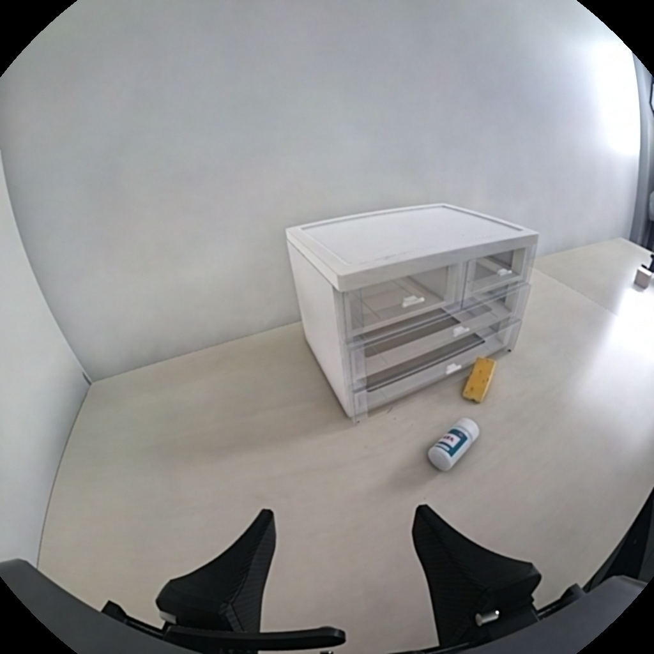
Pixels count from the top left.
Looking at the yellow block at pixel (x=479, y=378) and the surface at (x=443, y=193), the camera sits closer to the yellow block at pixel (x=479, y=378).
Looking at the surface at (x=278, y=630) and the white bottle at pixel (x=454, y=450), the camera sits closer to the surface at (x=278, y=630).
Looking at the surface at (x=457, y=430) and the surface at (x=304, y=207), the camera sits closer to the surface at (x=457, y=430).
